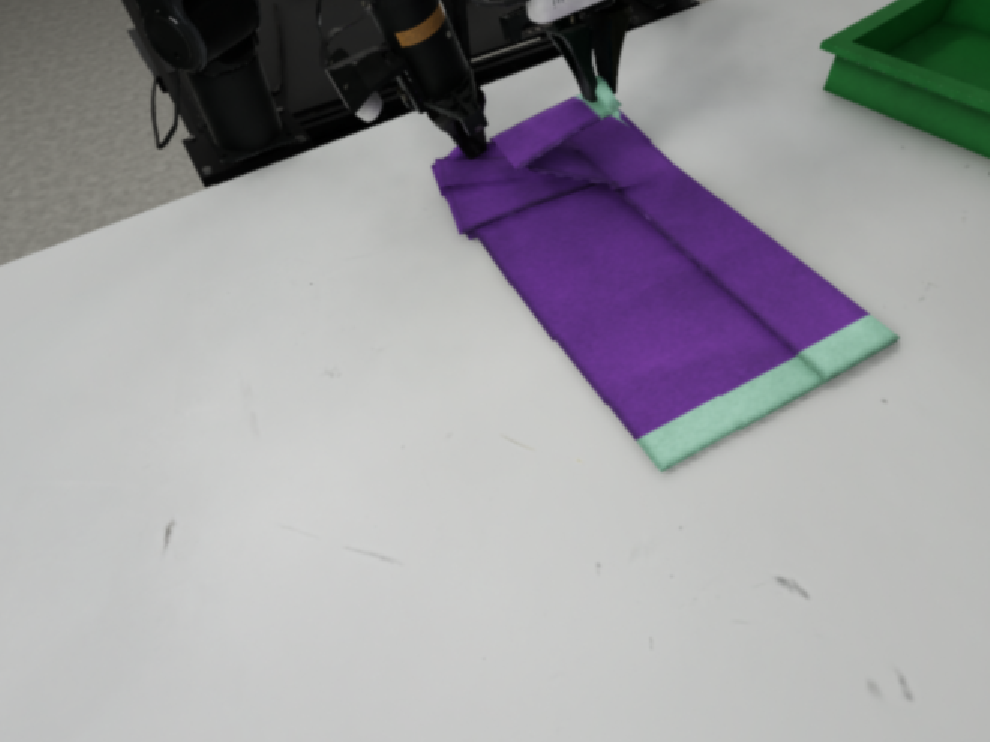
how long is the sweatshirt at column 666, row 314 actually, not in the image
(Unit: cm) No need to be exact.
33 cm.
